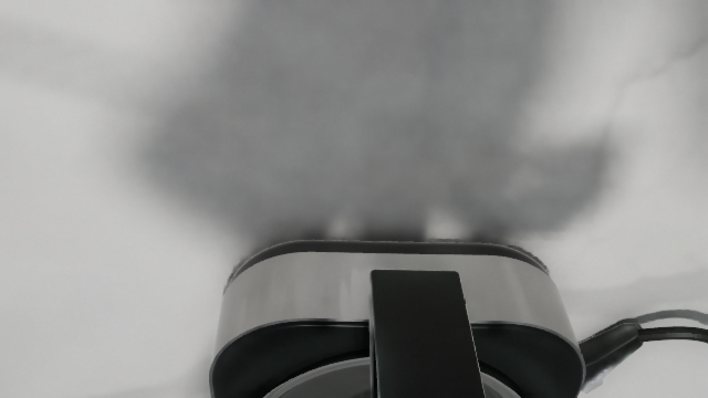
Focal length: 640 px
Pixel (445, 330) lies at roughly 17 cm from the camera.
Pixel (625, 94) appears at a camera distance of 22 cm.
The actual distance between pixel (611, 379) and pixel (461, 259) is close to 13 cm.
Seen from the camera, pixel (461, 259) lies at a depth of 24 cm.
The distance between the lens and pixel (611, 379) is 32 cm.
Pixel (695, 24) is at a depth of 20 cm.
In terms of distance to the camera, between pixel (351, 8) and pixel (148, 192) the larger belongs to pixel (148, 192).
